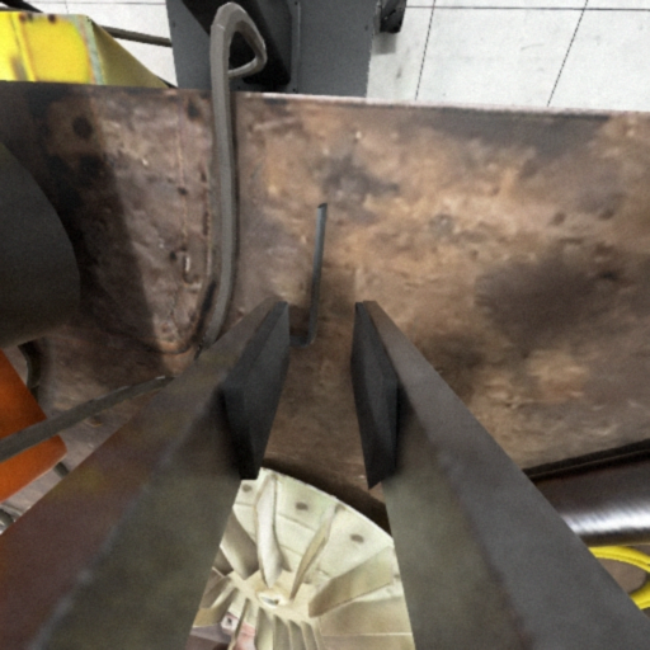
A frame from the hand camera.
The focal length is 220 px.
[request] How far are the gripper fingertips from the thin grey rod?
[reply] 5.5 cm.
[request] What is the current distance between the fingertips and point <626, 141>?
[reply] 12.3 cm.
[request] Euclidean distance, fingertips → point <28, 185>?
[reply] 12.7 cm.
[request] How do I reposition the tool tip sideways and up or down so it's aimed at point <210, 342>?
[reply] Left: 6.3 cm; down: 2.6 cm.
[request] Along the direction of approach, how far does point <210, 342> lie ahead of the tips?
[reply] 4.2 cm.
